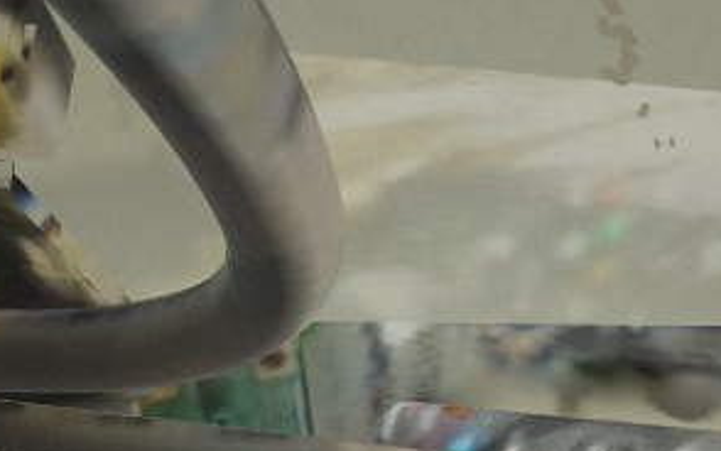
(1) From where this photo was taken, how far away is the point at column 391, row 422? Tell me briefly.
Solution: 10.7 inches, roughly.
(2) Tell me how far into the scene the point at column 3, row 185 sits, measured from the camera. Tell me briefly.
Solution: Roughly 8.6 inches from the viewpoint.
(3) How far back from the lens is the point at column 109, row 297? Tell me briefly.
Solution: About 9.9 inches.
